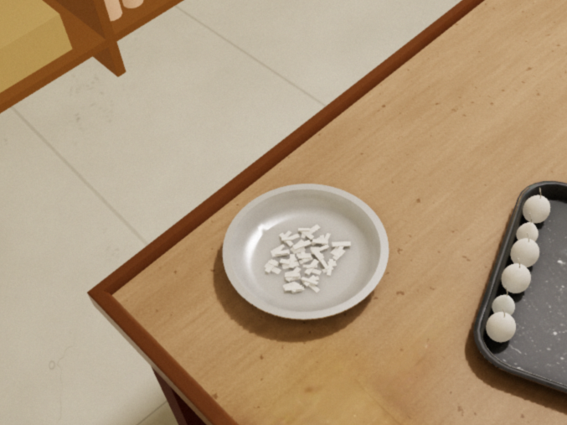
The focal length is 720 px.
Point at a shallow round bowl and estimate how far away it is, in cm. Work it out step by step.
Pixel: (296, 202)
Endpoints: (222, 251), (388, 251)
Apparent size = 388 - 222 = 166 px
True size ≈ 20.9 cm
Depth = focal length × true size / apparent size = 720 × 20.9 / 166 = 90.7 cm
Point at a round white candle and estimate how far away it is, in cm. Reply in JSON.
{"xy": [533, 204], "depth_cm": 89.6}
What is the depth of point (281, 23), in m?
2.092
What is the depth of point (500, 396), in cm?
79.6
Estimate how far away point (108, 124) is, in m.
1.949
